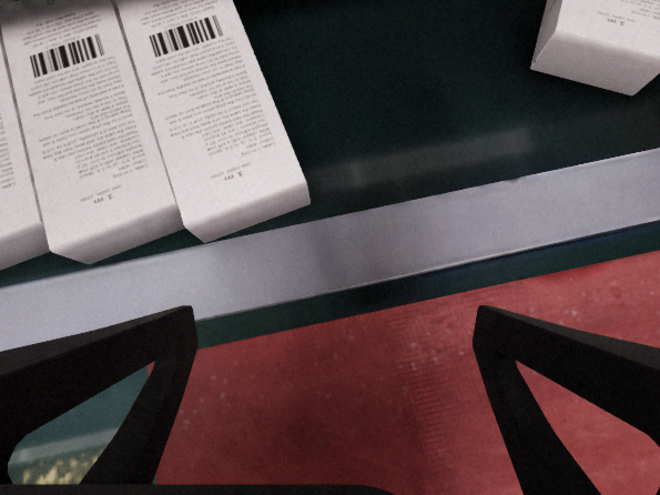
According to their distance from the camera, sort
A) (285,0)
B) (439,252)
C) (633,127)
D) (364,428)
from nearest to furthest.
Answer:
(364,428), (439,252), (633,127), (285,0)

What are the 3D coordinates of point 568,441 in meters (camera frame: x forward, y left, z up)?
(0.166, -0.107, -0.087)

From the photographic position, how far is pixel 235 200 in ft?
0.596

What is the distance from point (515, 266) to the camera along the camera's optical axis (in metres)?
0.196

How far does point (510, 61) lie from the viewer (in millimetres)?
234

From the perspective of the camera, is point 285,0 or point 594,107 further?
point 285,0

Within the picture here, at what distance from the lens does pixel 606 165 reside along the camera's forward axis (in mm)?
202

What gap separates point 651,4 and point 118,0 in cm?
29.9

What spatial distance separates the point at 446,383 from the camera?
173mm

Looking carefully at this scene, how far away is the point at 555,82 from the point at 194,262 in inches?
9.34

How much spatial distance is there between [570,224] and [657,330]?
0.206 feet

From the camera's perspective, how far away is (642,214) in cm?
19.5

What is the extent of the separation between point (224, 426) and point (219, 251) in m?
0.084

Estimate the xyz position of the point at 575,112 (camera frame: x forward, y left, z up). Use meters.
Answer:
(0.223, -0.147, 0.081)

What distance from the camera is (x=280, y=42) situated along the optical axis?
0.792 ft

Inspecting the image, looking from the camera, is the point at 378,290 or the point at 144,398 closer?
the point at 144,398

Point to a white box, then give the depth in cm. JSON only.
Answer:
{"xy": [173, 28], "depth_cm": 21.0}

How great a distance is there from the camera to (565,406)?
0.556 feet
